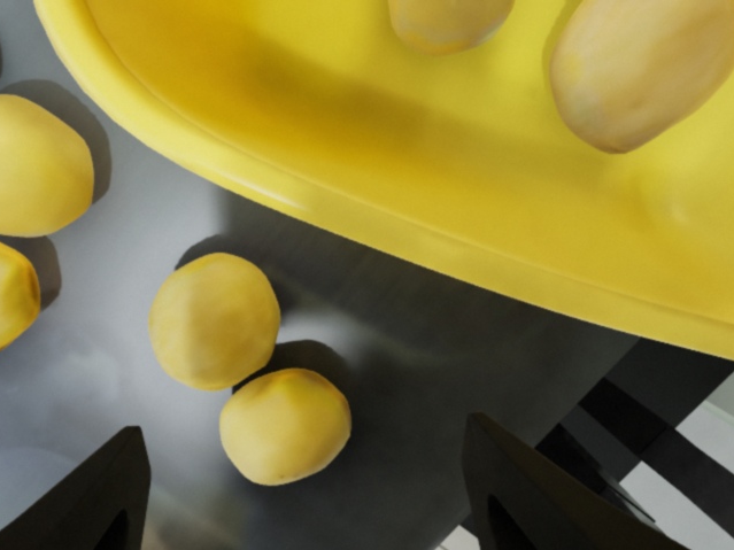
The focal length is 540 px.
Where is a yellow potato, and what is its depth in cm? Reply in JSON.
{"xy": [290, 421], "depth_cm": 17.4}
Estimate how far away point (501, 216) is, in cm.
14.2
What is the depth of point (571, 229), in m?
0.150
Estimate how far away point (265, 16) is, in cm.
17.0
